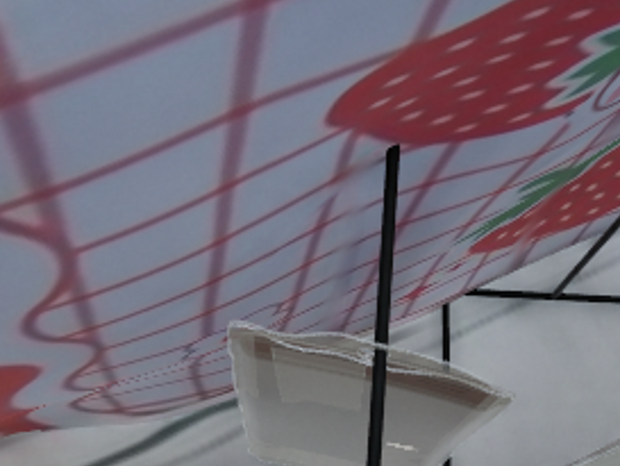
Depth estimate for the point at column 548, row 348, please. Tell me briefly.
The point at column 548, row 348 sits about 54.6cm away.
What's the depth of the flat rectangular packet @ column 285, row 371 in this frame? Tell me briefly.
About 28.5cm from the camera.
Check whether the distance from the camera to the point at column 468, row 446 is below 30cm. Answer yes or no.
no
